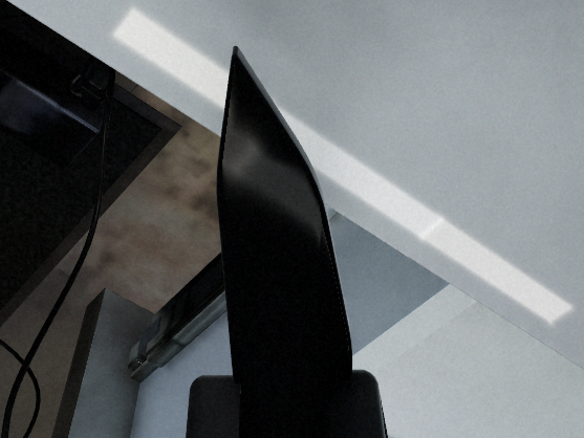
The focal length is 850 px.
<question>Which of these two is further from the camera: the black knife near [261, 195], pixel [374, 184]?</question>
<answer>Pixel [374, 184]</answer>
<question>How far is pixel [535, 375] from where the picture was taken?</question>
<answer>Approximately 43.2 centimeters</answer>
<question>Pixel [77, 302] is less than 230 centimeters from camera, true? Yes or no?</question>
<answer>Yes</answer>
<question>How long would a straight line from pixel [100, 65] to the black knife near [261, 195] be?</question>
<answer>Approximately 102.3 centimeters</answer>
